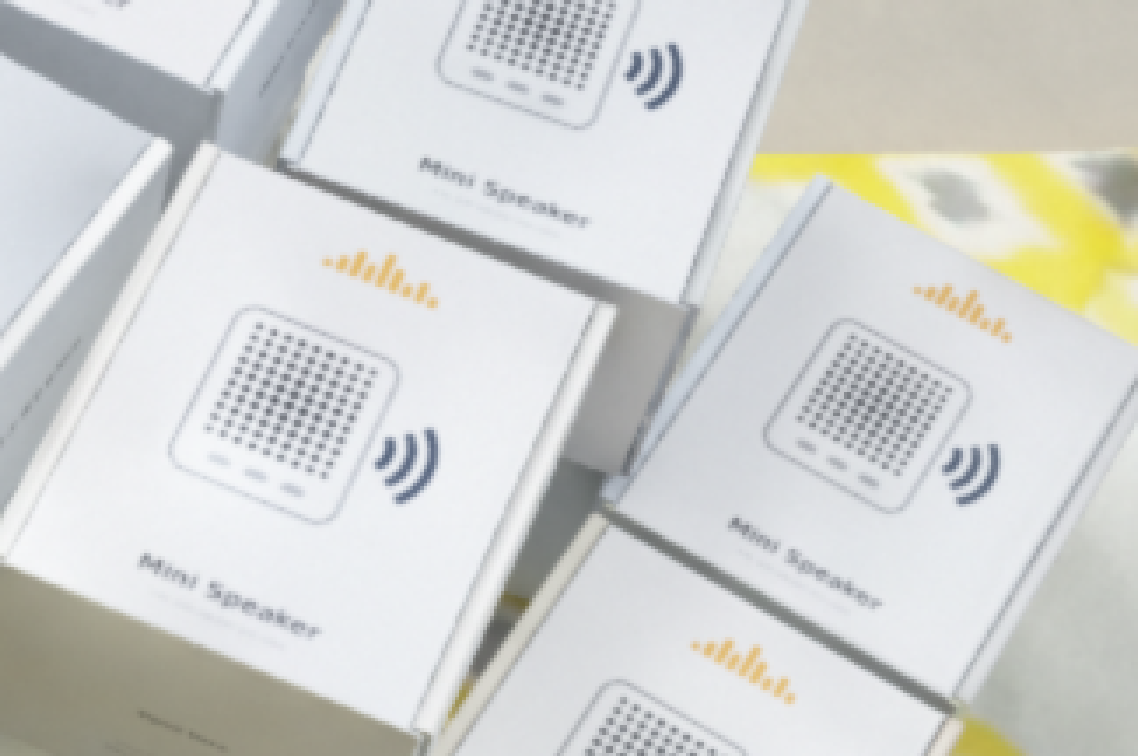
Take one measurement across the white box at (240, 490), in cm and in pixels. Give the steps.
Real size: about 13.1 cm
Edges: (56, 413), (496, 598)
Size in the image = sqrt((496 - 56)^2 + (598 - 413)^2) = 477 px
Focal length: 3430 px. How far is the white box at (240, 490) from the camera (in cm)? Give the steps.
Depth = focal length * real size / size in the image = 3430 * 13.1 / 477 = 94.2 cm
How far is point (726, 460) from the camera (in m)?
1.067
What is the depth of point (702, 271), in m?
0.990
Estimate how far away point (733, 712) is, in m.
1.023
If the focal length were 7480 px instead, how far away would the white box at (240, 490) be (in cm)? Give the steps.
Depth = focal length * real size / size in the image = 7480 * 13.1 / 477 = 205.4 cm
